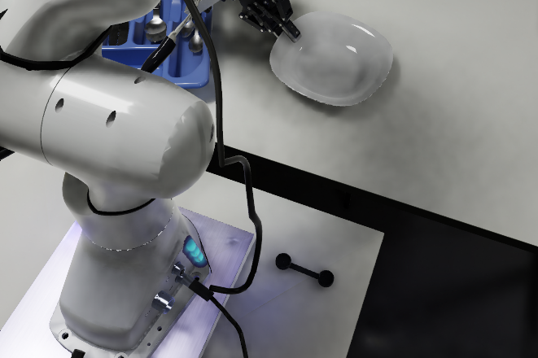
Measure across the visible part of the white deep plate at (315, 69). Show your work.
Actual size: about 21.2 cm
Edges: (281, 33), (382, 83)
Size in pixels = sqrt((382 - 281)^2 + (83 - 33)^2) = 113 px
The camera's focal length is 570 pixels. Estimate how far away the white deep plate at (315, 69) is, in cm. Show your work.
Depth = focal length * actual size / size in pixels = 570 * 21.2 / 113 = 106.9 cm
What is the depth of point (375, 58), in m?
1.061
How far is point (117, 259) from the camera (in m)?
0.669
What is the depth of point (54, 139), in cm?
47.8
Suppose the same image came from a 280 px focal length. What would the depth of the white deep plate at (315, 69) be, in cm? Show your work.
Depth = focal length * actual size / size in pixels = 280 * 21.2 / 113 = 52.5 cm
